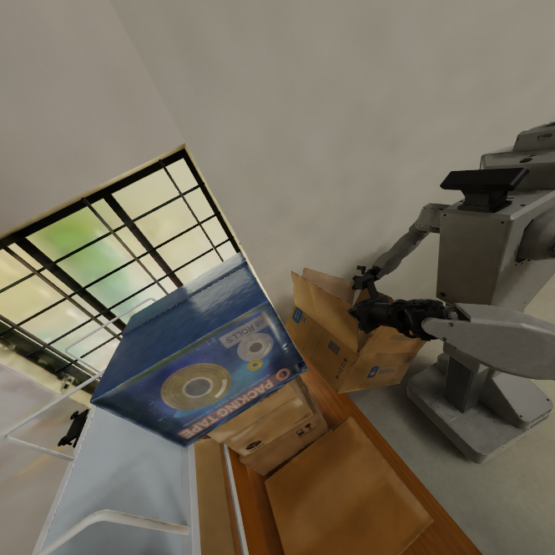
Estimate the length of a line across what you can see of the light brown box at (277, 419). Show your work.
True span: about 31.5 cm
Edge pixels: (238, 453), (304, 396)
Apparent span = sqrt((304 - 238)^2 + (453 - 396)^2) = 87 px
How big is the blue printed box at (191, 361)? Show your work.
True span: about 40.1 cm
Edge pixels: (108, 412), (276, 311)
Apparent span = sqrt((276 - 108)^2 + (412 - 311)^2) = 196 px
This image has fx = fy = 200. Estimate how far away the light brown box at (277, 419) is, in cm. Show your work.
Distance from the camera = focal length * true span / apparent span = 200 * 31.5 / 87 = 72.4 cm
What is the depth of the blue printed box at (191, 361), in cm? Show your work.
Distance from the camera = focal length * true span / apparent span = 200 * 40.1 / 196 = 40.9 cm
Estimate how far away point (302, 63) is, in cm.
87.4
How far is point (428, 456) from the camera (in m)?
1.349
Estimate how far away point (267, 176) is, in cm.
99.8
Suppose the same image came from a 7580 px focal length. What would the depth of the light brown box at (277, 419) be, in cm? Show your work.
Distance from the camera = focal length * true span / apparent span = 7580 * 31.5 / 87 = 2744.5 cm
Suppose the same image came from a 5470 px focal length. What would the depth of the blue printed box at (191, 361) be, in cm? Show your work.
Distance from the camera = focal length * true span / apparent span = 5470 * 40.1 / 196 = 1119.1 cm
